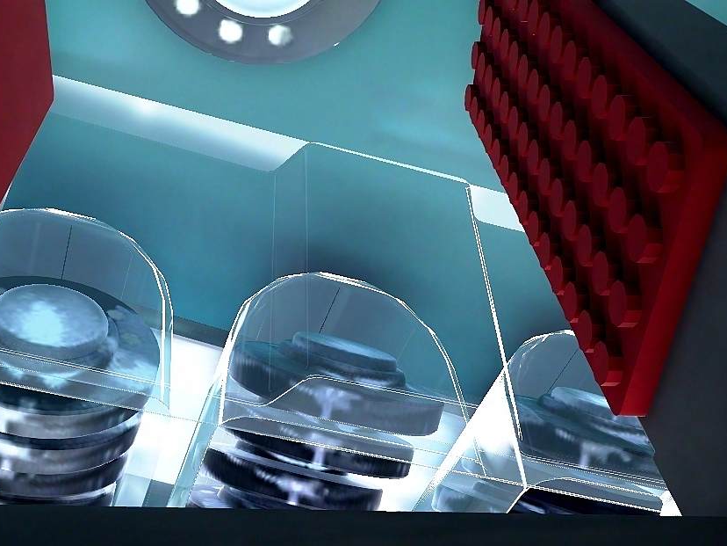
Q1. Is the point at (230, 463) positioned less than 6.4 inches from the arm's fingertips?
A1. yes

Q2. Are you pointing at the point at (262, 436) closely enough that the miss is under 2 inches?
A2. no

